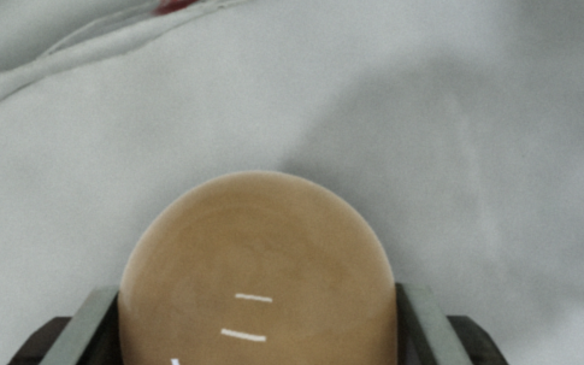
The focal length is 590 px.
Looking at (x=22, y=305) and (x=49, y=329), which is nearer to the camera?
(x=49, y=329)

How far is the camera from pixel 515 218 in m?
0.108

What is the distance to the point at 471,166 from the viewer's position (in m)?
0.108

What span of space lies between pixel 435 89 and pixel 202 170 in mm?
48

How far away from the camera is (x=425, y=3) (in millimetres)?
98

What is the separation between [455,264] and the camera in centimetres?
11.9

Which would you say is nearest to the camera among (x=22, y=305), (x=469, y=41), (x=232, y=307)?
(x=232, y=307)

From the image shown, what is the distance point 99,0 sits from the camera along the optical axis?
0.428 feet

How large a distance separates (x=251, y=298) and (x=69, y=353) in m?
0.025

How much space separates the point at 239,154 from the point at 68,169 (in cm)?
3.3

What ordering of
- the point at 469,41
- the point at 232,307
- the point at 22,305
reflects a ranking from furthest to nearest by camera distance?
the point at 22,305 → the point at 469,41 → the point at 232,307

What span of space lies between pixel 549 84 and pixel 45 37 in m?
0.107

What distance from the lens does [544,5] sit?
8.5 centimetres

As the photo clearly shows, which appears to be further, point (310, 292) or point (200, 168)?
point (200, 168)

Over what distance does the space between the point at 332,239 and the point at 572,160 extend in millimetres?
42

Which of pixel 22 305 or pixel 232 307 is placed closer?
pixel 232 307

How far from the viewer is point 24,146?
11.1 centimetres

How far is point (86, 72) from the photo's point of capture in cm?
11.0

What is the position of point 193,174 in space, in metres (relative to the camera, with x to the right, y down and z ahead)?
(-0.020, -0.002, 0.118)

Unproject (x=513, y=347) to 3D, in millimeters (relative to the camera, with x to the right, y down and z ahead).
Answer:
(45, 33, 122)

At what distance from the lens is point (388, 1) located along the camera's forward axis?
0.330 ft

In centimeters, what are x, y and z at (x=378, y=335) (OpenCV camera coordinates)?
(1.2, 2.1, 8.4)

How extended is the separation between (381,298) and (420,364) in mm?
12
